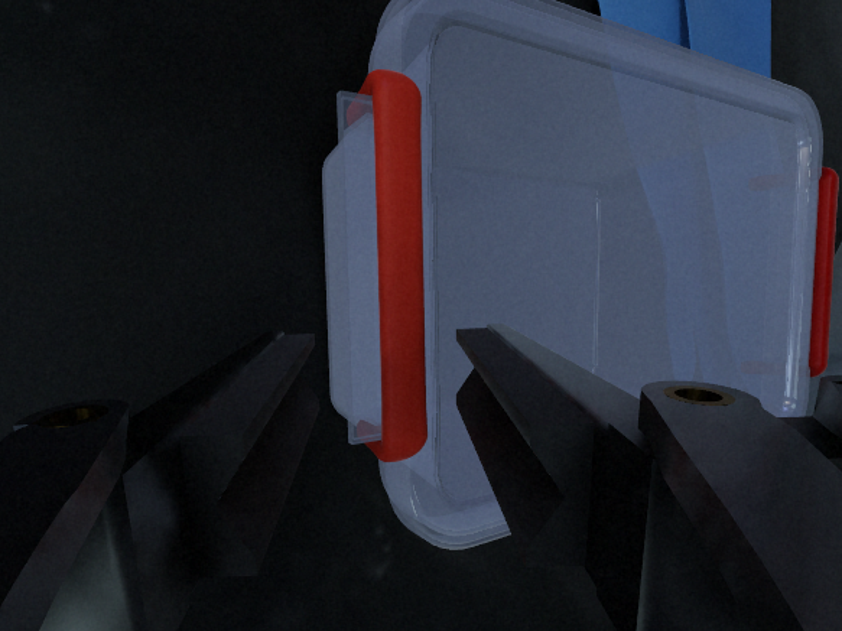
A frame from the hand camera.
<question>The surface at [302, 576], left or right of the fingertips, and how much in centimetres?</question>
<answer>left: 3.6</answer>
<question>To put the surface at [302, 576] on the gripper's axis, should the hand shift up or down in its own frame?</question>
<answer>down</answer>
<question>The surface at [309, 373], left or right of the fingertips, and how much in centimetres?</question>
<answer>left: 3.2</answer>
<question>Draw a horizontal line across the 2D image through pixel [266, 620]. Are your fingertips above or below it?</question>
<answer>above</answer>
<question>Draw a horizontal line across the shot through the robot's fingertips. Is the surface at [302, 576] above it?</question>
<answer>no</answer>
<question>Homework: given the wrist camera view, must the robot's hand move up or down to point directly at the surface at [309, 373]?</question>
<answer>down</answer>
